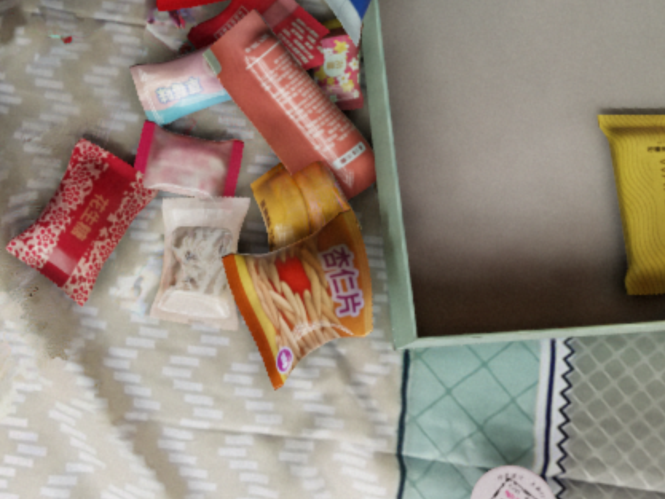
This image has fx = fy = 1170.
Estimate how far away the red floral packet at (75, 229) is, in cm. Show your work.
Real size ≈ 7.7 cm
Edge pixels: (44, 276), (122, 161)
Apparent size = √((122 - 44)² + (276 - 161)²) = 139 px
Depth = focal length × real size / apparent size = 1170 × 7.7 / 139 = 64.8 cm
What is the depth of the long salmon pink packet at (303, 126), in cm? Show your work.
Real size ≈ 11.5 cm
Edge pixels: (224, 34), (359, 192)
Apparent size = √((359 - 224)² + (192 - 34)²) = 208 px
Depth = focal length × real size / apparent size = 1170 × 11.5 / 208 = 64.7 cm
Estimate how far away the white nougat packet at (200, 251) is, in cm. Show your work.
Real size ≈ 7.1 cm
Edge pixels: (194, 324), (205, 196)
Apparent size = √((205 - 194)² + (324 - 196)²) = 128 px
Depth = focal length × real size / apparent size = 1170 × 7.1 / 128 = 64.9 cm
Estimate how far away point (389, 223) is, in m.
0.62
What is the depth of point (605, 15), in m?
0.68
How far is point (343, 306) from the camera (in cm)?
59.6
